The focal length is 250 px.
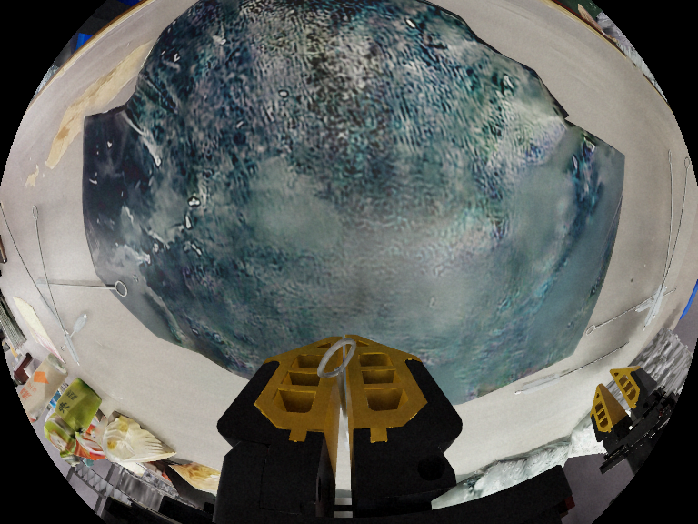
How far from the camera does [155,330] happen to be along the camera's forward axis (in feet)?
0.442

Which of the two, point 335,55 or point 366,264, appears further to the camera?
point 366,264

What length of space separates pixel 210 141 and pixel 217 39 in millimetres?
49

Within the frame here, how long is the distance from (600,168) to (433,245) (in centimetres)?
12.7

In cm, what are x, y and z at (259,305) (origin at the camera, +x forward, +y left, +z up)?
(12.2, 4.7, -2.3)

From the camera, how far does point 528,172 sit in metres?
0.092

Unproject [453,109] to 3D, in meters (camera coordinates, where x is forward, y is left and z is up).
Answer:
(0.082, -0.043, 0.063)

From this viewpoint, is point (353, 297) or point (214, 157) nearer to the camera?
point (214, 157)

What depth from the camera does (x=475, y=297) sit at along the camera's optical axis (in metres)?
0.122

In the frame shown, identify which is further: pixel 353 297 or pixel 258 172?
pixel 353 297

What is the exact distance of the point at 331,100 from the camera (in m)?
0.081

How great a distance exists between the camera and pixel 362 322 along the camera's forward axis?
127 millimetres

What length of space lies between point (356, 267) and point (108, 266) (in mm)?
169

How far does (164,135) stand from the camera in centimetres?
8.2

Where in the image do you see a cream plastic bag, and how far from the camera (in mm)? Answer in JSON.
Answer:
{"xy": [125, 428], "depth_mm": 219}

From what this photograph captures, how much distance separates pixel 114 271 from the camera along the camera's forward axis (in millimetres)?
114

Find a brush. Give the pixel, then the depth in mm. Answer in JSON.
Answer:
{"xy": [543, 382], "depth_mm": 166}

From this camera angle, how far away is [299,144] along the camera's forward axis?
0.292ft

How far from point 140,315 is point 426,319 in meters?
0.192
